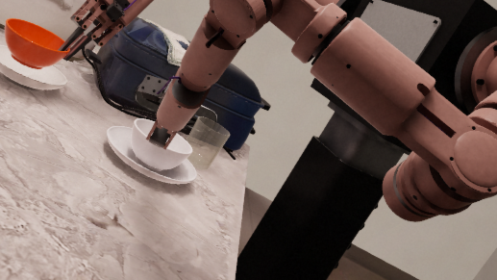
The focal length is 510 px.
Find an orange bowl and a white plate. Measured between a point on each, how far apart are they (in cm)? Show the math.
Orange bowl: at (34, 39), depth ~ 93.8 cm
White plate: at (181, 172), depth ~ 92.7 cm
Difference across the image ~ 36.1 cm
Depth difference = 93.8 - 92.7 = 1.1 cm
Total distance = sqrt(difference across the image**2 + depth difference**2) = sqrt(36.1**2 + 1.1**2) = 36.1 cm
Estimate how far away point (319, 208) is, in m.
1.015
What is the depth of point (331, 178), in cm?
100.5
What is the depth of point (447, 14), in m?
0.881
